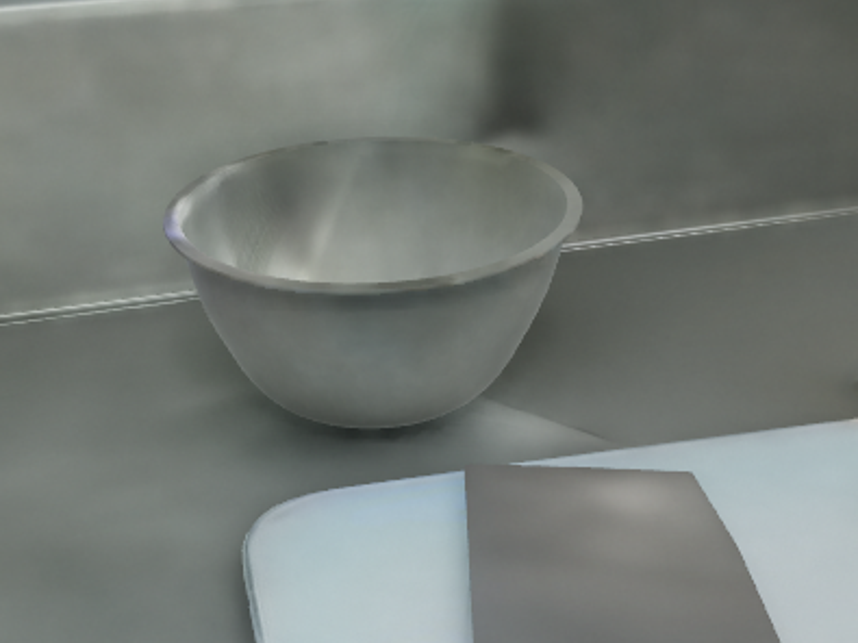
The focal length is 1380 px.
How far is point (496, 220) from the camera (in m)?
0.611
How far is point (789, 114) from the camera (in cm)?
72.1
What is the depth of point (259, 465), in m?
0.526
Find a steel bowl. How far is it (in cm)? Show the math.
Pixel: (381, 285)
Edge pixels: (193, 282), (549, 282)
Apparent span = 549 - 193 = 356 px
Physical span ~ 13.5 cm
Depth = focal length * physical span / apparent span = 1380 * 13.5 / 356 = 52.3 cm
